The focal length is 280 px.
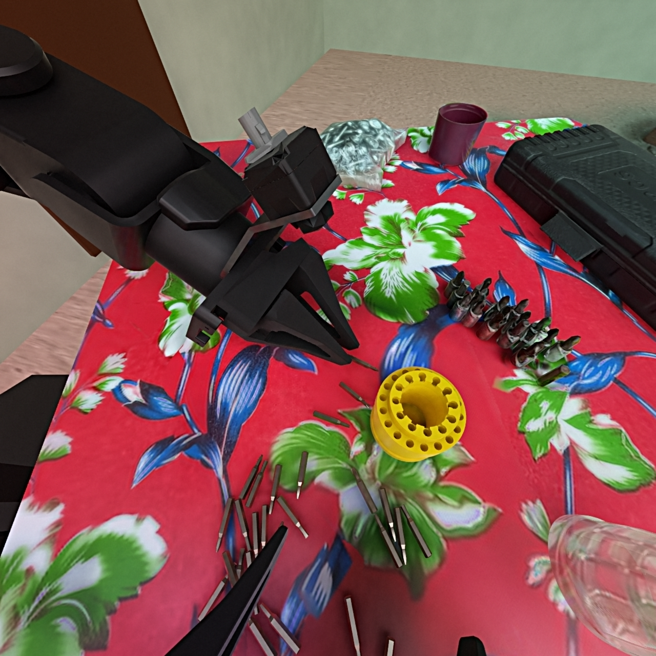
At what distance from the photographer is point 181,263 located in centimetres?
16.1

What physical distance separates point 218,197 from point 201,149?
0.035 meters

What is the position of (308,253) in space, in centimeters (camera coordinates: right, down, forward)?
(-1.2, -4.7, 17.8)

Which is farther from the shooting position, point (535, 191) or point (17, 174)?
point (535, 191)

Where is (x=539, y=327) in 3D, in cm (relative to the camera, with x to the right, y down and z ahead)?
(16.1, 0.0, 21.6)

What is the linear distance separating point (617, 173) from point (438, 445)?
32.7cm

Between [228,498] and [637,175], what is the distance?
448mm

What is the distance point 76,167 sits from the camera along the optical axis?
0.430 feet

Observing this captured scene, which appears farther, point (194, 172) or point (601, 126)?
point (601, 126)

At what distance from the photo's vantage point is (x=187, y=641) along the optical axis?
0.086 metres

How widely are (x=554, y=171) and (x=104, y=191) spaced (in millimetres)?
370

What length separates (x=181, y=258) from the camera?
0.159m

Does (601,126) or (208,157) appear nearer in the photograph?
(208,157)

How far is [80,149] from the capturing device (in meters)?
0.134

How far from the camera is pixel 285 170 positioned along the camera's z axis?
0.316 ft

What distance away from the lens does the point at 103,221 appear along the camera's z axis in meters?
0.137

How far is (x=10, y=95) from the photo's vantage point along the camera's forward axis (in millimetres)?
136

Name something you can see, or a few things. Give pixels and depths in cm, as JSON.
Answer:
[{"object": "yellow tiered screwdriver bit holder", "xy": [411, 416], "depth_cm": 19.7}]
